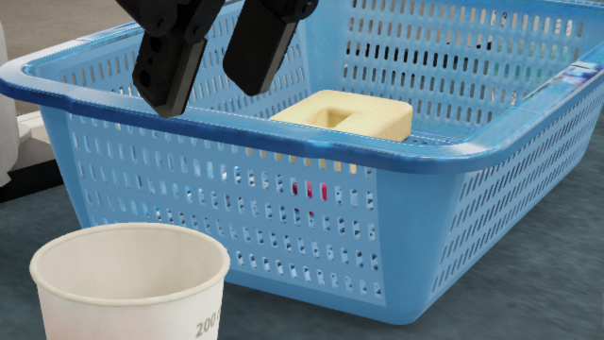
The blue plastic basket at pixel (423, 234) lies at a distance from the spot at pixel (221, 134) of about 98 millimeters.
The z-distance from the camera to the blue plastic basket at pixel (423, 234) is 535 millimeters.
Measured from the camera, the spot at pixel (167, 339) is 421 millimeters away.
